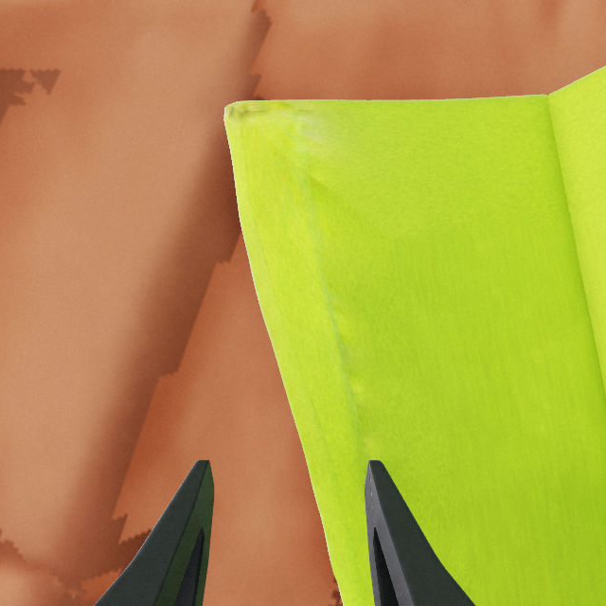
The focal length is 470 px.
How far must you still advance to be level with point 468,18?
about 7 inches

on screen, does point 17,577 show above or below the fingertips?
below

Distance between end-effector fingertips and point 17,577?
about 5 inches

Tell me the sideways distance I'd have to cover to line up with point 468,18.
right: 3 inches

